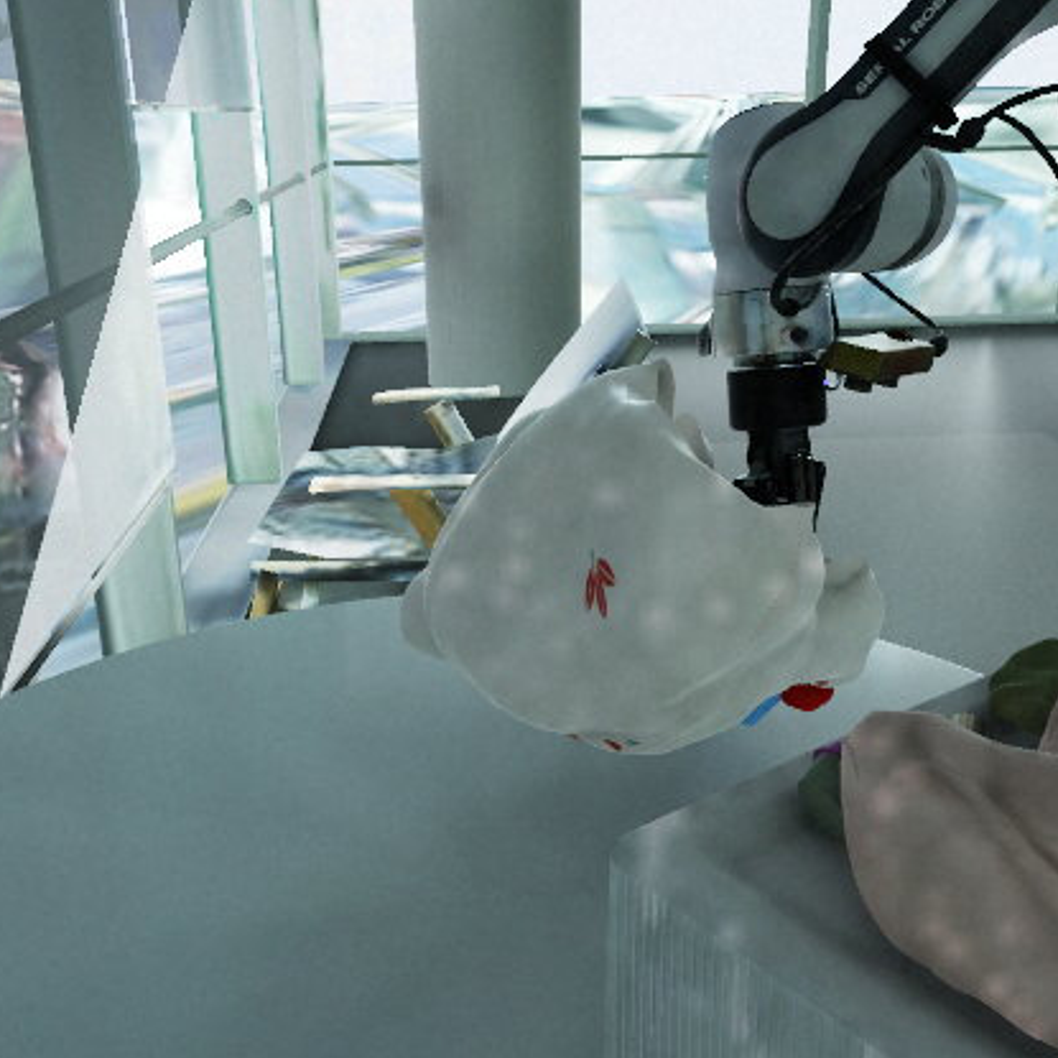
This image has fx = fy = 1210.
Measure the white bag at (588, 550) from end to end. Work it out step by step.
Actual size ≈ 25.5 cm
Endpoints: (489, 455), (754, 711)
Size in pixels = √((754 - 489)² + (711 - 455)²) = 368 px
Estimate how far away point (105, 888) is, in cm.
76.3
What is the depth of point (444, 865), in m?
0.779
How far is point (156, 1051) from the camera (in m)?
0.630
